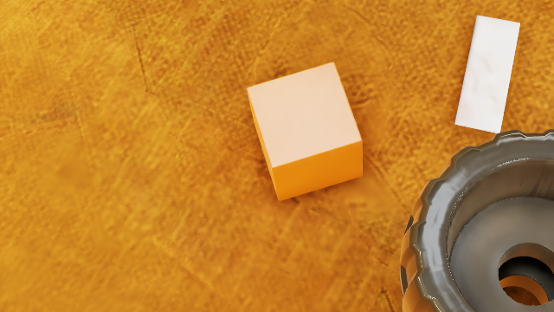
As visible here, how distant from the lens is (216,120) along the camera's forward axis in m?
0.323

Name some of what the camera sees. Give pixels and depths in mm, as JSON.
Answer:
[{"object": "small orange cube", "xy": [299, 135], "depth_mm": 290}]

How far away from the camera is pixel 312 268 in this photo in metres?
0.302

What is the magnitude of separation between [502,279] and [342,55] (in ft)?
0.283

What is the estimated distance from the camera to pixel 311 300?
29.9 centimetres

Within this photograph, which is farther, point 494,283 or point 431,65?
point 431,65

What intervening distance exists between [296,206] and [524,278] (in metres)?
0.067

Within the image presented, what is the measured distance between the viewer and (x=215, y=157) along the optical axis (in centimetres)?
31.8

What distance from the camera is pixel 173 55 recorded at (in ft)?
1.089

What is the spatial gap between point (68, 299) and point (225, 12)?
0.100m

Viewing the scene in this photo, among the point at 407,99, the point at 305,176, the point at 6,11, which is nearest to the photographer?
the point at 305,176

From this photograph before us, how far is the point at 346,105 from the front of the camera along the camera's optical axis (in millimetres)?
292

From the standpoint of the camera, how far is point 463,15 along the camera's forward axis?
0.331 m

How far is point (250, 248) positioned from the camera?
12.05 inches

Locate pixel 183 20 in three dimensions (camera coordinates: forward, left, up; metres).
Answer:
(0.337, 0.029, 0.042)

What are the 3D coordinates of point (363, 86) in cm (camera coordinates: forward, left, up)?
(32.4, -2.6, 2.1)

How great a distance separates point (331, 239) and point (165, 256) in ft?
0.155
